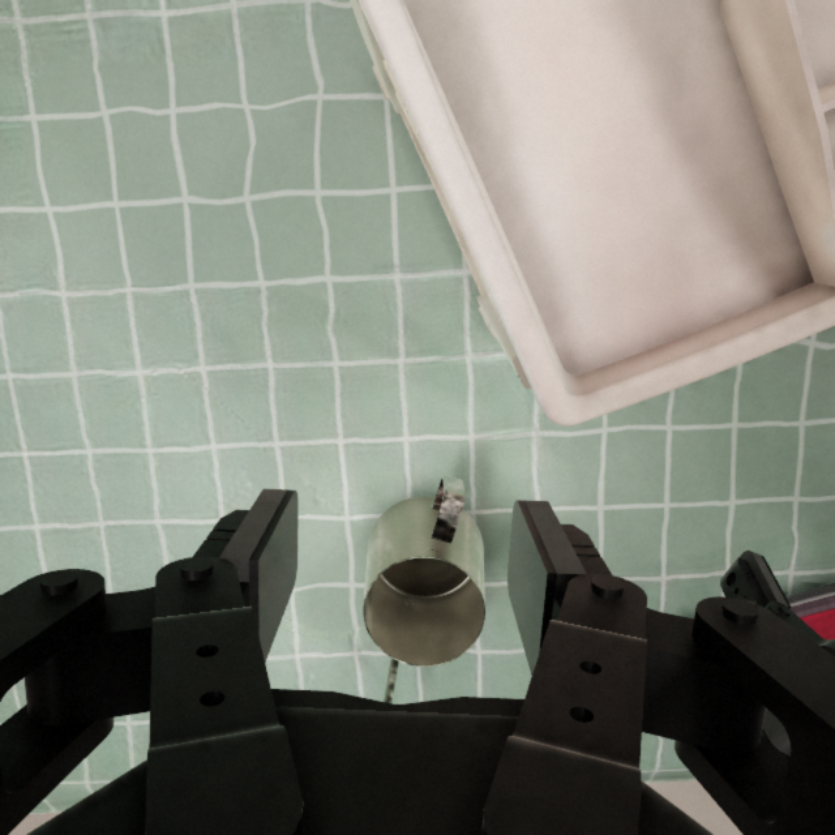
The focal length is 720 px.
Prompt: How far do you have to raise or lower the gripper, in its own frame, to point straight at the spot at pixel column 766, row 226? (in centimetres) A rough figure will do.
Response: up 7 cm

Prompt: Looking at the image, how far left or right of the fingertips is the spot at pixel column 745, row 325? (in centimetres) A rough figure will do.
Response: right 10 cm

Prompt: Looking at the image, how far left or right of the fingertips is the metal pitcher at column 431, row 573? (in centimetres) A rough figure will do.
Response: right 1 cm

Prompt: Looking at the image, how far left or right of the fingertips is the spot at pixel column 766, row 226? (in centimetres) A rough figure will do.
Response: right 11 cm

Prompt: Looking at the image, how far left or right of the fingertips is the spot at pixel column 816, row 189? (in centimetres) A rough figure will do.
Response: right 11 cm

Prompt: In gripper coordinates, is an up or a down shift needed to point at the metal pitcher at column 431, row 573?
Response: down

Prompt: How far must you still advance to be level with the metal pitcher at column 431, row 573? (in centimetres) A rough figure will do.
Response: 27 cm

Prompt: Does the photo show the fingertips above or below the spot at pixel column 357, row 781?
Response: above

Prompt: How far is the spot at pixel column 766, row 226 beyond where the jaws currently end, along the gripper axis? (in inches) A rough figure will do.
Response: 3 in

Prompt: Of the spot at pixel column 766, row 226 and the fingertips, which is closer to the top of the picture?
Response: the spot at pixel column 766, row 226

